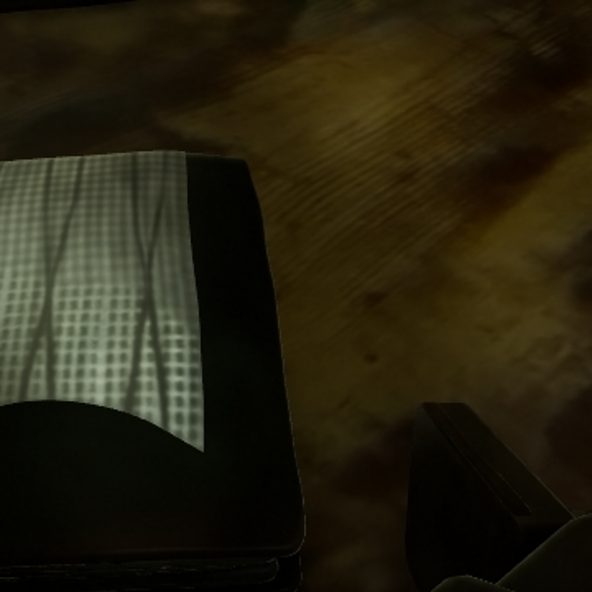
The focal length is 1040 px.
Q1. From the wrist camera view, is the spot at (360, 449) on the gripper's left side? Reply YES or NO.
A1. NO

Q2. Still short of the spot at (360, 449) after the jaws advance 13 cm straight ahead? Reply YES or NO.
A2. NO

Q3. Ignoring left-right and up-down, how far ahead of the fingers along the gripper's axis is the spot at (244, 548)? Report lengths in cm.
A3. 1.7 cm

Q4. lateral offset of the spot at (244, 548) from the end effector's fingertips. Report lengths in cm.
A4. 2.6 cm right

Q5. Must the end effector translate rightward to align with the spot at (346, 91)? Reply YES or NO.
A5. YES

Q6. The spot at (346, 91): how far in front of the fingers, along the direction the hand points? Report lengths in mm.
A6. 184 mm

